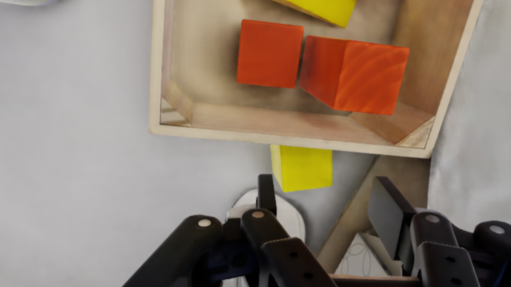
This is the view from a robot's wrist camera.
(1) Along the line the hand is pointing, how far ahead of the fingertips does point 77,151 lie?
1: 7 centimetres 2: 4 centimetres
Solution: 2
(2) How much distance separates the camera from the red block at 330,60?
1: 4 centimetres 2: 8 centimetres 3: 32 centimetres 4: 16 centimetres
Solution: 4
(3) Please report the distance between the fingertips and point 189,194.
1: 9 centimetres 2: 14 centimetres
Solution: 1
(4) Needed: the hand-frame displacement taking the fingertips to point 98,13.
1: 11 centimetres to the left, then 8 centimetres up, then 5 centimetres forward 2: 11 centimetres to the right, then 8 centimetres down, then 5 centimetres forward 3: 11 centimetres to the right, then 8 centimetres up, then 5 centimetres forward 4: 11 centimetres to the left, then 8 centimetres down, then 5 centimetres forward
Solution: 1
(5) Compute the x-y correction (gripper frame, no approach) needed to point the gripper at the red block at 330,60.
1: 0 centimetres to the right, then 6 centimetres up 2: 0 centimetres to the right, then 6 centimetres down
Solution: 1
